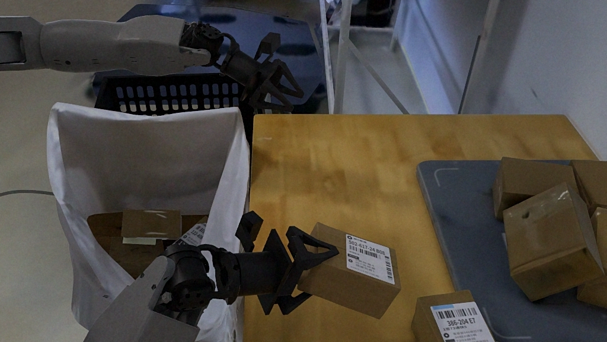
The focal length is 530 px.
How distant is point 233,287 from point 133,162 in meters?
0.695

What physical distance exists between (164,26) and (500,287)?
2.651ft

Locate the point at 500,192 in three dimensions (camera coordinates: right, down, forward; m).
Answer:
(0.396, 0.042, 1.067)

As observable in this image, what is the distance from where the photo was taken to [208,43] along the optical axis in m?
1.045

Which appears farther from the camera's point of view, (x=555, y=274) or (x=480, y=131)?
(x=480, y=131)

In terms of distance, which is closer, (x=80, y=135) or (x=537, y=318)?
(x=537, y=318)

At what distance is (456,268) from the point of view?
988 millimetres

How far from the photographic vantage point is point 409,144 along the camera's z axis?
4.307 ft

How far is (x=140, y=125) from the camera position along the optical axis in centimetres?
113.9

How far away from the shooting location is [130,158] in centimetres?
124.5

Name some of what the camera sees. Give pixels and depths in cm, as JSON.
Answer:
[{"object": "large taped brown parcel", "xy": [553, 259], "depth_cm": 87.1}]

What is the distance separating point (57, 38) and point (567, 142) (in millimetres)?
1201

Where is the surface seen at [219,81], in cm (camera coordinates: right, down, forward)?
(-26.7, -28.4, 169.1)

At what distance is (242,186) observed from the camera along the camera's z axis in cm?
117.6

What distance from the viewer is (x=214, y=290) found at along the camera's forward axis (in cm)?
69.3

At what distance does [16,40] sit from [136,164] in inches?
14.27

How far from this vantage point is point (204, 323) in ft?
3.585

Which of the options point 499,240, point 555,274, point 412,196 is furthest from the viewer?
point 412,196
